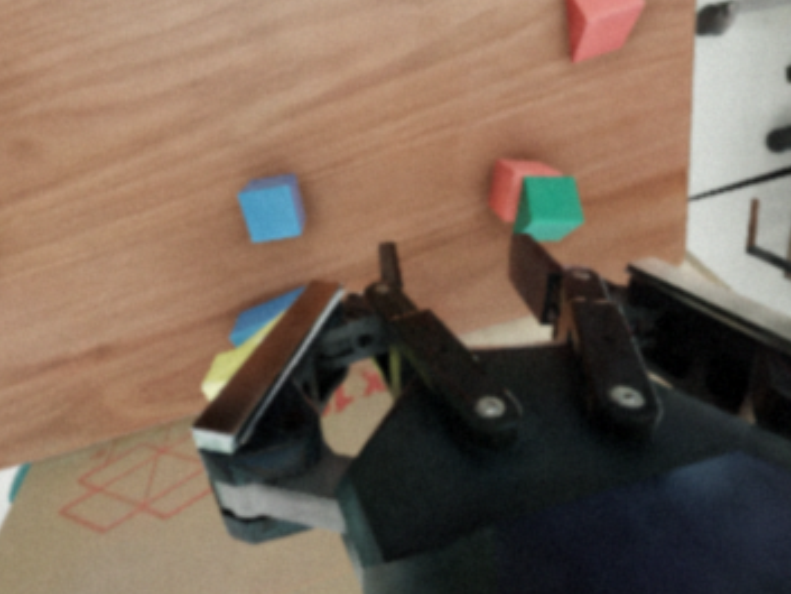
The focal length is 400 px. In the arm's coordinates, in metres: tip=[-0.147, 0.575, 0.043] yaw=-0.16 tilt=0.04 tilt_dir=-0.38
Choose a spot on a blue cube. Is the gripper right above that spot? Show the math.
Blue cube: pixel (265, 202)
Going straight down, the gripper lands at: (418, 195)
Error right in the picture ≈ -0.090 m
Error up in the picture ≈ 0.013 m
Picture right, in the arm's axes = (cos(yaw), sin(yaw)) = (cos(-0.16), sin(-0.16)) = (0.987, -0.159)
Picture up, in the arm's axes = (-sin(yaw), cos(yaw)) = (0.159, 0.987)
Move = error right × picture right + error up × picture up = -0.090 × (0.987, -0.159) + 0.013 × (0.159, 0.987) = (-0.087, 0.027) m
New position = tip + move = (-0.147, 0.575) + (-0.087, 0.027) = (-0.234, 0.602) m
Distance to move = √((-0.087)² + 0.027²) = 0.091 m
Lined up (within 0.02 m)? 0.091 ≥ 0.02, so no
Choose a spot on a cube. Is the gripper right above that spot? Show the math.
Cube: pixel (498, 200)
Going straight down, the gripper lands at: (418, 195)
Error right in the picture ≈ 0.046 m
Error up in the picture ≈ -0.002 m
Picture right, in the arm's axes = (cos(yaw), sin(yaw)) = (cos(-0.16), sin(-0.16)) = (0.987, -0.159)
Picture up, in the arm's axes = (-sin(yaw), cos(yaw)) = (0.159, 0.987)
Move = error right × picture right + error up × picture up = 0.046 × (0.987, -0.159) + (-0.002) × (0.159, 0.987) = (0.045, -0.009) m
New position = tip + move = (-0.147, 0.575) + (0.045, -0.009) = (-0.102, 0.566) m
Distance to move = √(0.045² + (-0.009)²) = 0.046 m
Lined up (within 0.02 m)? 0.046 ≥ 0.02, so no
